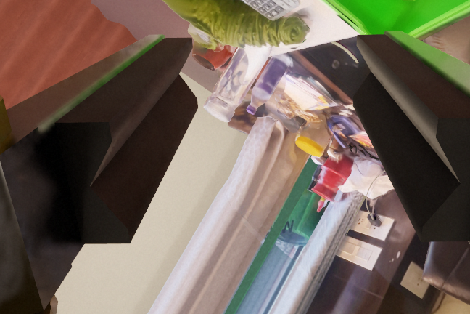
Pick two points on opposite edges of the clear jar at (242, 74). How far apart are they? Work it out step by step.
Actual size ≈ 8.4 cm
Edges: (227, 65), (253, 81)
Size in pixels = √((253 − 227)² + (81 − 65)²) = 31 px
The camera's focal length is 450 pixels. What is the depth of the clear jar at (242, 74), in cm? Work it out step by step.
Distance = focal length × actual size / size in pixels = 450 × 8.4 / 31 = 121.9 cm
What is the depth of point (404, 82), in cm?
7.7
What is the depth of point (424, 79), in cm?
7.9
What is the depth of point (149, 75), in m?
0.085
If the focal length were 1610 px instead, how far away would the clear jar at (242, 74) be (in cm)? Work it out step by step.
Distance = focal length × actual size / size in pixels = 1610 × 8.4 / 31 = 436.3 cm
